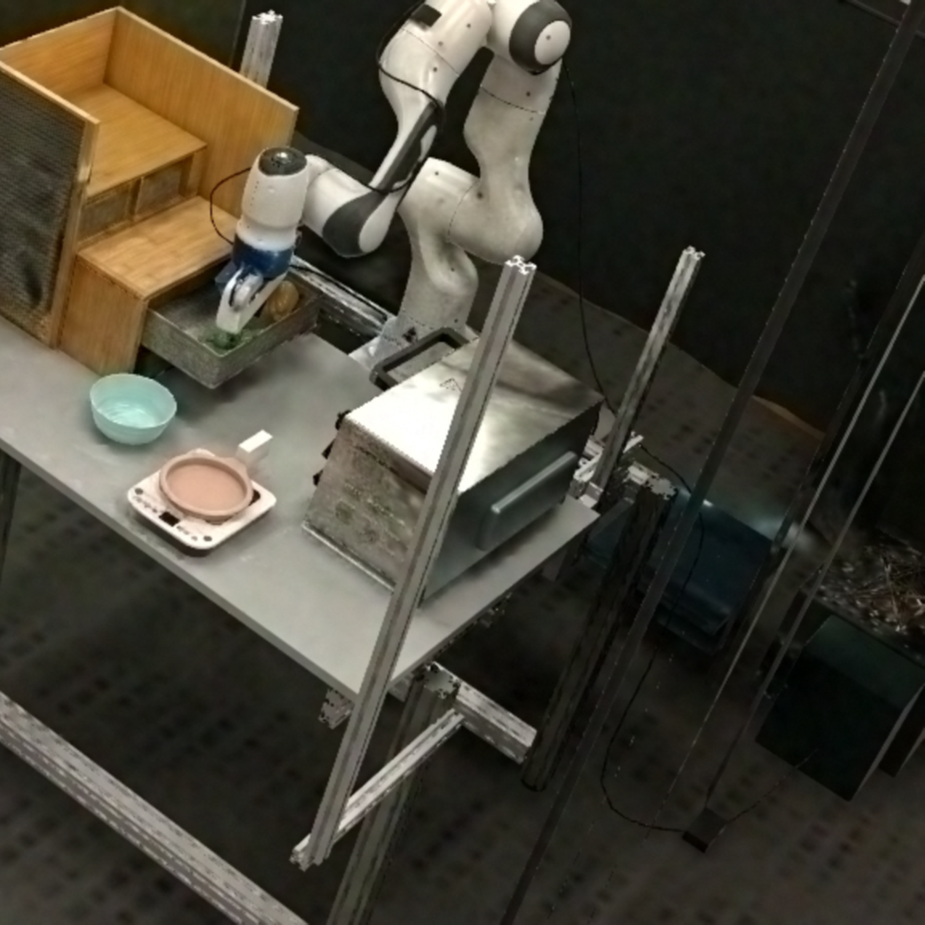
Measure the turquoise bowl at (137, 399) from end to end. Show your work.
Real span ≈ 12.9 cm
Edges: (91, 409), (176, 409)
Apparent span = 176 − 91 = 85 px
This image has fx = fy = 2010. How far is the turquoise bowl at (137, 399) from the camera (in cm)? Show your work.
Distance = focal length × real span ÷ apparent span = 2010 × 12.9 ÷ 85 = 305.0 cm
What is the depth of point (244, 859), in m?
3.503
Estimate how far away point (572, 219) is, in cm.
392.3
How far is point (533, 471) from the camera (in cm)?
285.3
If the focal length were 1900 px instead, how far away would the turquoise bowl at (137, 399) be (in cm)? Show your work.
Distance = focal length × real span ÷ apparent span = 1900 × 12.9 ÷ 85 = 288.4 cm
